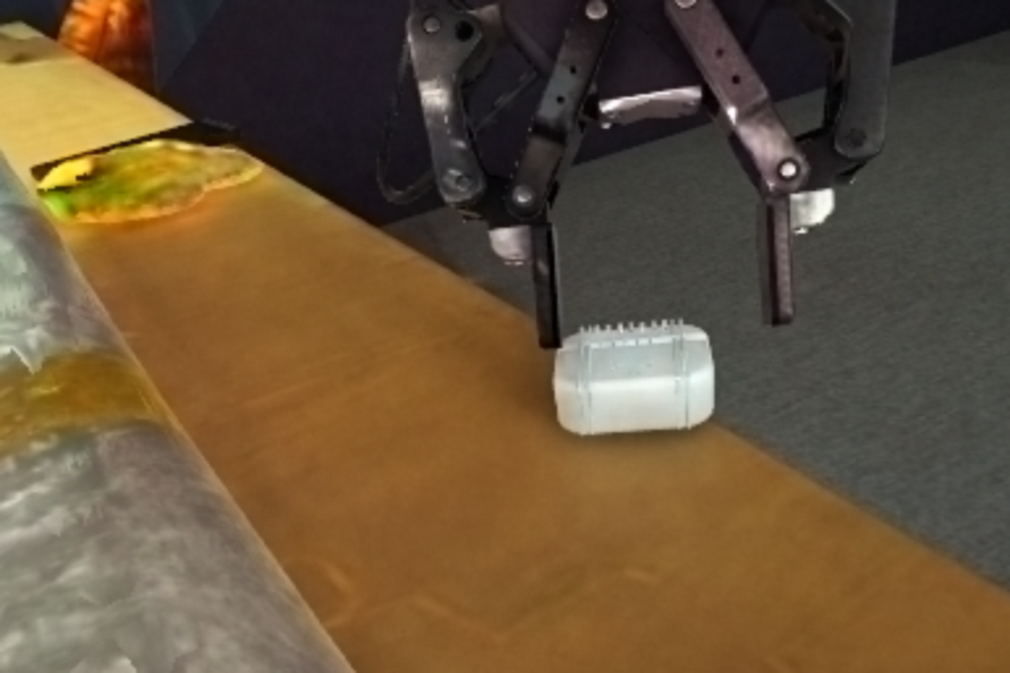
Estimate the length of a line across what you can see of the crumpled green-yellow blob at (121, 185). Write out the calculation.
Actual span ≈ 13.1 cm
Edges: (44, 203), (251, 156)
Apparent span = √((251 − 44)² + (203 − 156)²) = 212 px
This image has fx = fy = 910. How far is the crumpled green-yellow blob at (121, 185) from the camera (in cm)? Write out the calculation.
Distance = focal length × actual span / apparent span = 910 × 13.1 / 212 = 56.2 cm
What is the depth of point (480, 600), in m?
0.229
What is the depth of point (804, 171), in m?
0.259
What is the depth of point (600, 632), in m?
0.214
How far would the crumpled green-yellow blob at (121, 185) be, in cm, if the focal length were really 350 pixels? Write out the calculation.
Distance = focal length × actual span / apparent span = 350 × 13.1 / 212 = 21.6 cm
